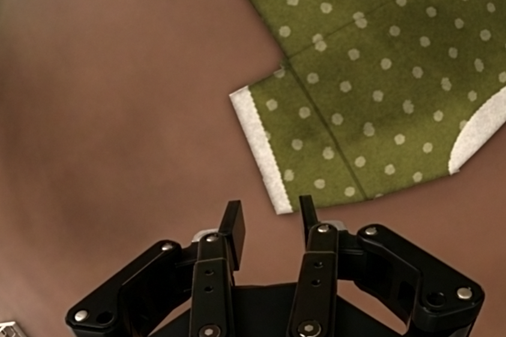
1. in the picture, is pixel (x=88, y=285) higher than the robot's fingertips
no
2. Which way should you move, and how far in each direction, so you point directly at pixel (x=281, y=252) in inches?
0.3 right / 3.1 down
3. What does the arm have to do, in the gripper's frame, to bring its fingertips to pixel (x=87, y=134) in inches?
7.3 left / 1.1 up / 4.1 forward
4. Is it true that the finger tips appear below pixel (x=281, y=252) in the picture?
no
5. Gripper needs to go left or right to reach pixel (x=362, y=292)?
right
